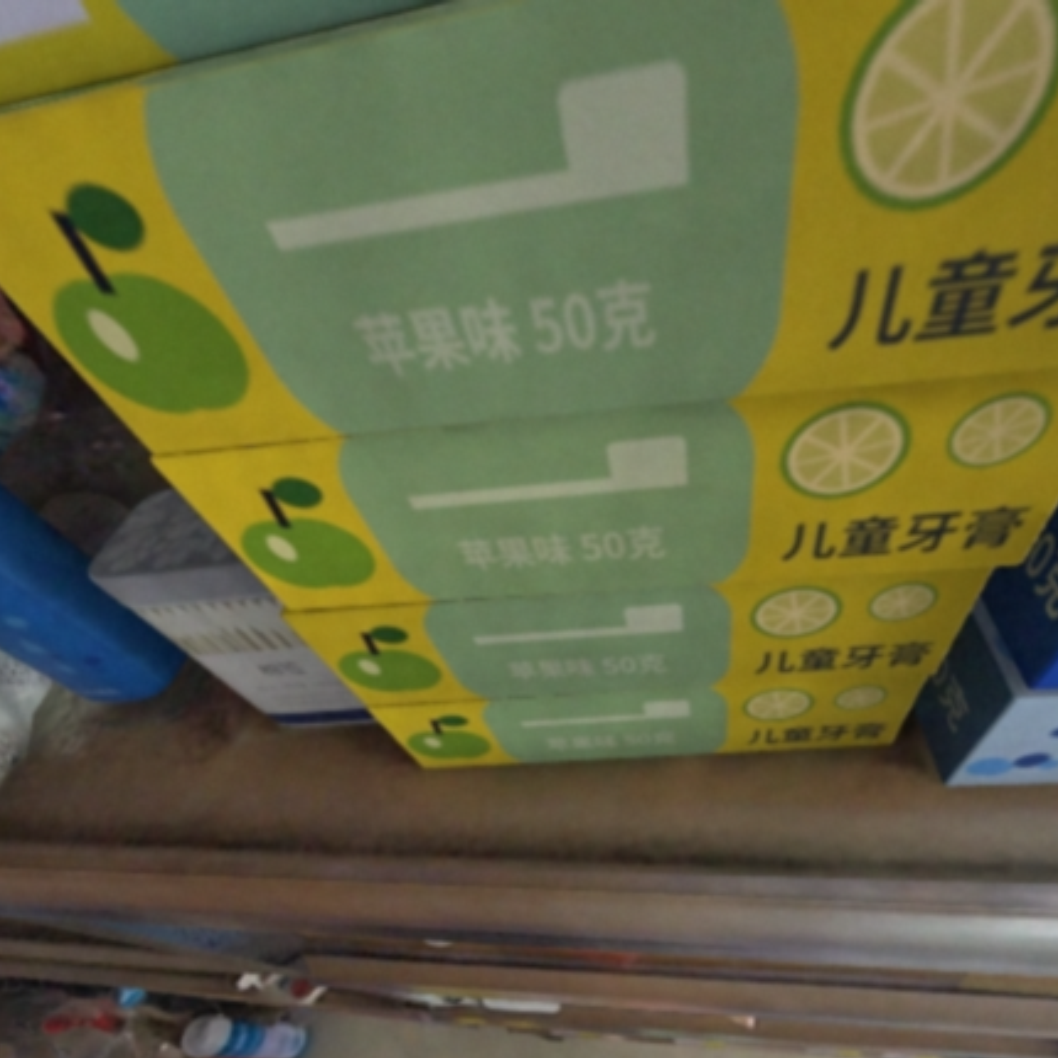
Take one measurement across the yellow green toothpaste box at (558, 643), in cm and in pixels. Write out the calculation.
Physical span ~ 14.3 cm
Endpoints: (320, 657), (963, 620)
Span in the image = sqrt((963 - 320)**2 + (657 - 620)**2) = 644 px
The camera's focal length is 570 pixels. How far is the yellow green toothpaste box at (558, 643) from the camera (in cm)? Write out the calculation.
Depth = focal length * physical span / span in the image = 570 * 14.3 / 644 = 12.7 cm
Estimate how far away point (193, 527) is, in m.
0.148
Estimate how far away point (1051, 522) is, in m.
0.107
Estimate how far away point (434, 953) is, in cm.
39.9
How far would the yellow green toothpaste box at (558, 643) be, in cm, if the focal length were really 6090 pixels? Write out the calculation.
Depth = focal length * physical span / span in the image = 6090 * 14.3 / 644 = 135.2 cm
